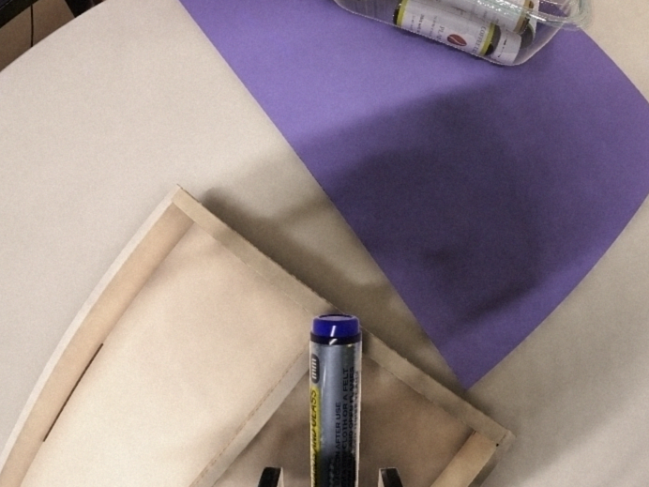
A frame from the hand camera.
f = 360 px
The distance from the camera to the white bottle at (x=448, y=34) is 7.0 inches.
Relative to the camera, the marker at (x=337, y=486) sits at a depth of 4.3 inches.
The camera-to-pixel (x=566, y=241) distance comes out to 6.4 inches.
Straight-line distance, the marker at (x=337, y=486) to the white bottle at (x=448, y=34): 9.1 inches.
